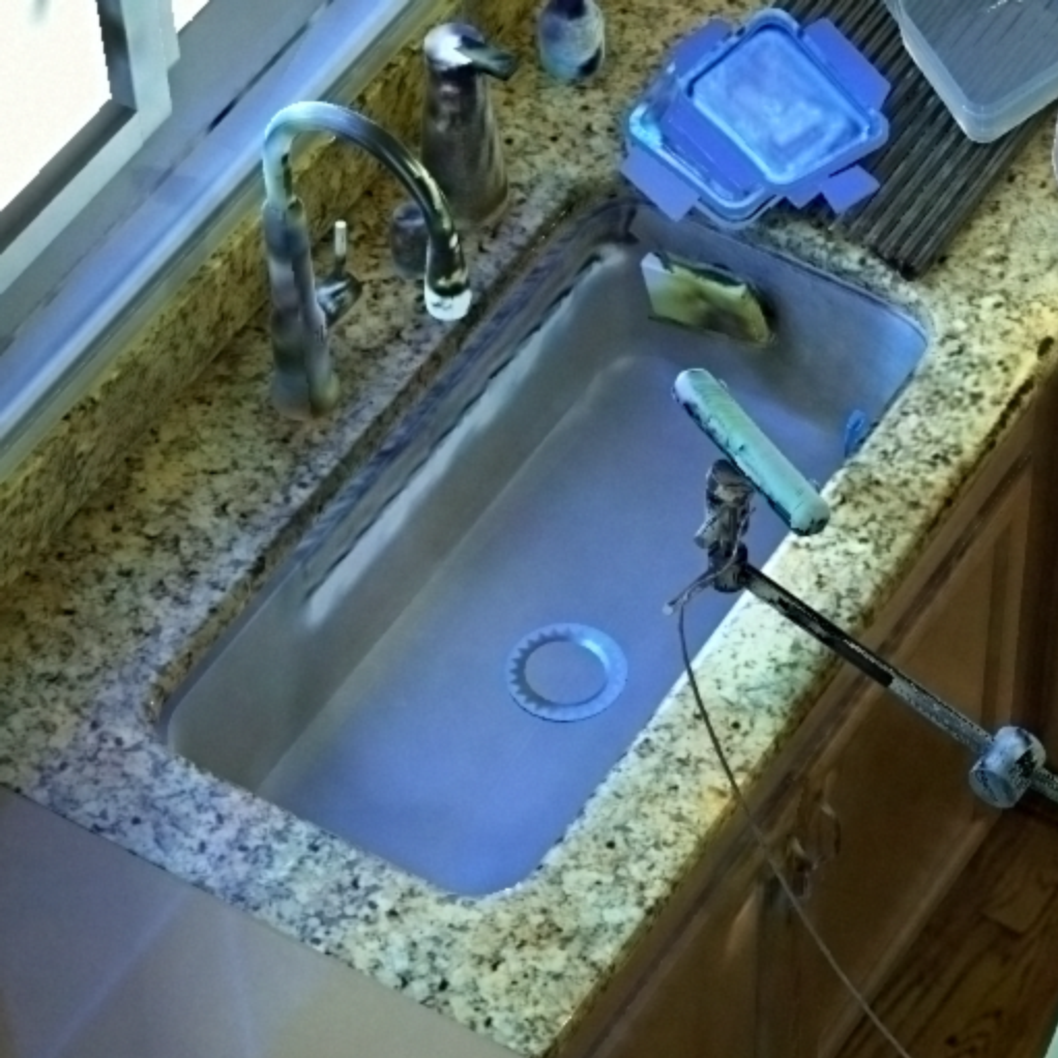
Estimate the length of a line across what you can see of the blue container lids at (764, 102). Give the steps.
Physical span ~ 19.4 cm
Edges: (681, 86), (887, 126)
Span in pixels = sqrt((887 - 681)**2 + (126 - 86)**2) = 210 px
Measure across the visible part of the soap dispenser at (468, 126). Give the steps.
Physical span ~ 7.0 cm
Edges: (420, 124), (498, 128)
Span in pixels = sqrt((498 - 420)**2 + (128 - 124)**2) = 78 px
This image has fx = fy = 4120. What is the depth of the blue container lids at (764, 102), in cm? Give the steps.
Distance from the camera = focal length * physical span / span in pixels = 4120 * 19.4 / 210 = 380.6 cm
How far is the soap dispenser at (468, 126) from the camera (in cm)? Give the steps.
Distance from the camera = focal length * physical span / span in pixels = 4120 * 7.0 / 78 = 369.7 cm
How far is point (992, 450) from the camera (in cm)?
360.6
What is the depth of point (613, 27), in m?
3.920
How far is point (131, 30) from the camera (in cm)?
341.3
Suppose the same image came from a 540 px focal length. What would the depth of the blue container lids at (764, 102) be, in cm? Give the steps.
Distance from the camera = focal length * physical span / span in pixels = 540 * 19.4 / 210 = 49.9 cm
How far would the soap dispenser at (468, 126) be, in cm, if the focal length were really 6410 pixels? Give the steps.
Distance from the camera = focal length * physical span / span in pixels = 6410 * 7.0 / 78 = 575.3 cm
